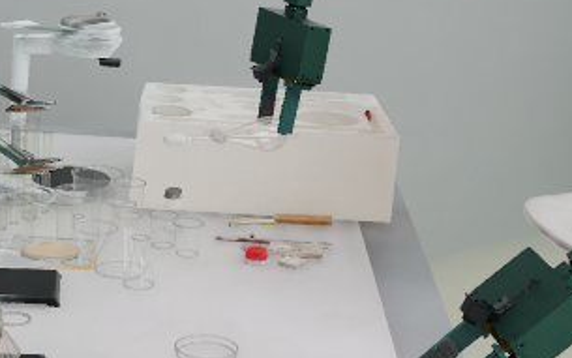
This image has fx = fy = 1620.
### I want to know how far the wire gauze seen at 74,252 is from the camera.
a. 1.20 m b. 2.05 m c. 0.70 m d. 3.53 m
b

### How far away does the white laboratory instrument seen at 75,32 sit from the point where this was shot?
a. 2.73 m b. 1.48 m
a

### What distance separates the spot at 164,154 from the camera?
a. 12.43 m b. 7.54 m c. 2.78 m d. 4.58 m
c

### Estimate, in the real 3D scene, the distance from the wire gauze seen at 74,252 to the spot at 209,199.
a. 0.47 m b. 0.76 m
b

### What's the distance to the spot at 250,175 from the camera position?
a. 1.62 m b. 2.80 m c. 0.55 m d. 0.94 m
b

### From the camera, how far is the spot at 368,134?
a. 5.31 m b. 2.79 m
b

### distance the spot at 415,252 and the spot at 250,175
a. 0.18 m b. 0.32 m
b

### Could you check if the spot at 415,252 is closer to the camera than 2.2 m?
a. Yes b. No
b

